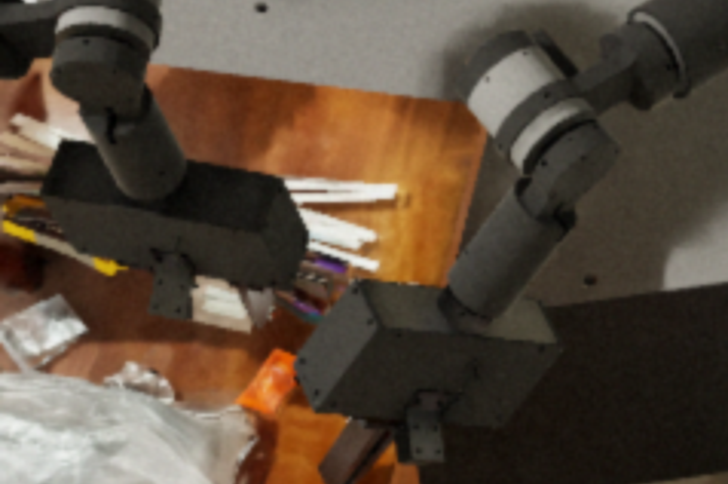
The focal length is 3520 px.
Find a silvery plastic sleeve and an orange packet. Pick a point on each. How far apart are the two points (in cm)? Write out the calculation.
Silvery plastic sleeve: at (41, 341), depth ≈ 244.0 cm
Orange packet: at (264, 390), depth ≈ 241.4 cm
Offset in the image plane ≈ 16.2 cm
Depth offset = 244.0 − 241.4 = 2.6 cm
Straight-line distance = √(offset in the image plane² + depth offset²) = √(16.2² + 2.6²) = 16.4 cm
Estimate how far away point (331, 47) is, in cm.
278.3
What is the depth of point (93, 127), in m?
2.193
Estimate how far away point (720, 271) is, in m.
2.656
